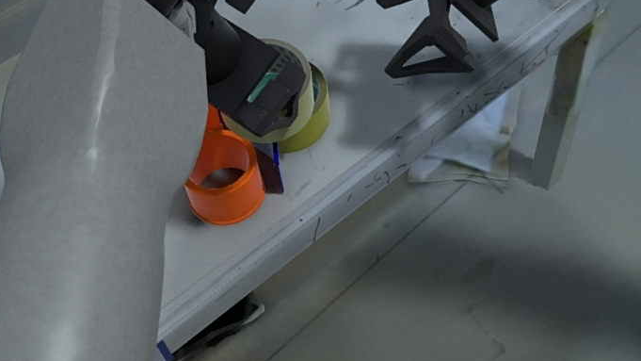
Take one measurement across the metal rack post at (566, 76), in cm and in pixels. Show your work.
Physical span ≈ 5.0 cm
Edge pixels: (553, 74), (589, 82)
Span in pixels = √((589 − 553)² + (82 − 74)²) = 37 px
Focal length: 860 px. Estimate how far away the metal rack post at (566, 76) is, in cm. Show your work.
Depth = focal length × physical span / span in pixels = 860 × 5.0 / 37 = 116.2 cm
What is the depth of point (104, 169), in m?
0.47
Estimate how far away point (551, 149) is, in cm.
130.9
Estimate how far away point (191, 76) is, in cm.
55.9
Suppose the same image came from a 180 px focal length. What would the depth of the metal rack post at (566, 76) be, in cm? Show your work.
Depth = focal length × physical span / span in pixels = 180 × 5.0 / 37 = 24.3 cm
